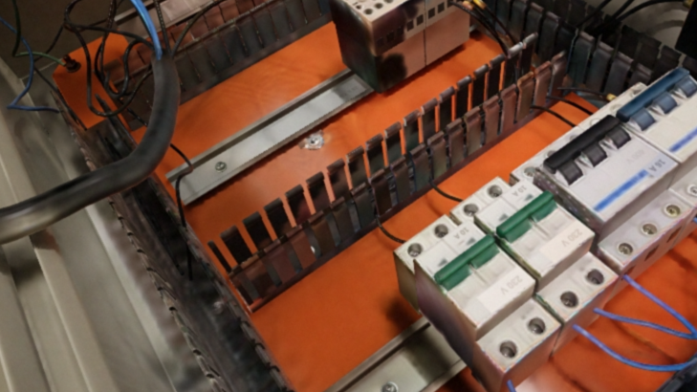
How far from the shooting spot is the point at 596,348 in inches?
11.59

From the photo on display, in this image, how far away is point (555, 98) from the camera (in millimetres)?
374

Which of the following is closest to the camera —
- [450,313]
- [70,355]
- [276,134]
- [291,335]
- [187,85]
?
[70,355]

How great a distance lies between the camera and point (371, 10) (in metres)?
0.37

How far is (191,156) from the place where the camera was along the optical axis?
42.1cm

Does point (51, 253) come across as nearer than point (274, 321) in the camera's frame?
Yes

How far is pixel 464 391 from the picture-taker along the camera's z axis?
0.29 meters

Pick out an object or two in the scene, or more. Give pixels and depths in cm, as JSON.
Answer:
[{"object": "green breaker toggle", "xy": [534, 211], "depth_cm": 26.5}, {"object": "black breaker toggle", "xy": [584, 148], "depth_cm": 28.1}, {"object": "blue breaker toggle", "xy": [643, 119], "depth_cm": 29.0}]

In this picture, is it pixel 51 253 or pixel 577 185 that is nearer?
pixel 51 253

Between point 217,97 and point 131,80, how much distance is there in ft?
0.22

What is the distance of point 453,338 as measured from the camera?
0.28 m

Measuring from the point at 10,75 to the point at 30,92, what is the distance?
22 mm

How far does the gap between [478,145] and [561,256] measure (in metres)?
0.13

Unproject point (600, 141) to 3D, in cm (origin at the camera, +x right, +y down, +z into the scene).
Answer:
(13.3, -2.9, 28.9)

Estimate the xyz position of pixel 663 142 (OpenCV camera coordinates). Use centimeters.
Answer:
(16.2, -2.7, 28.2)

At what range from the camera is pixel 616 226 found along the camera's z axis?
278mm

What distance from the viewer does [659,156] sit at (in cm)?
27.8

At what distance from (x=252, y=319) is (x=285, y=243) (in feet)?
0.18
